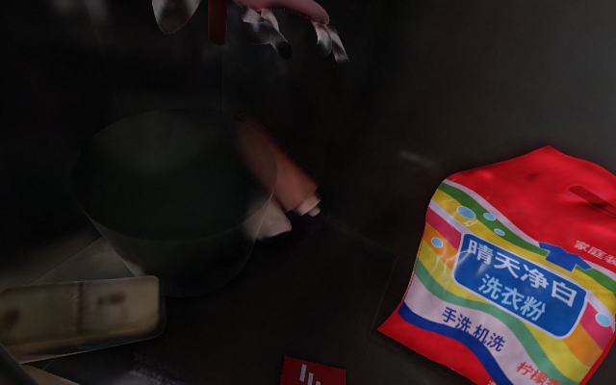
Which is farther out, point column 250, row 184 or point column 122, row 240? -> Point column 250, row 184
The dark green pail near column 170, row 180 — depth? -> 11.5 inches
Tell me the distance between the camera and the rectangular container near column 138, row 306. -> 11.5 inches
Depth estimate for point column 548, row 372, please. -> 12.5 inches
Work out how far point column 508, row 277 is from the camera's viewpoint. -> 13.2 inches
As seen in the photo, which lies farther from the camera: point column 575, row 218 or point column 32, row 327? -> Point column 575, row 218
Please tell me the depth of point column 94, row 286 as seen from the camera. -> 11.6 inches
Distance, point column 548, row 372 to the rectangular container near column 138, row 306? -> 18.4 inches
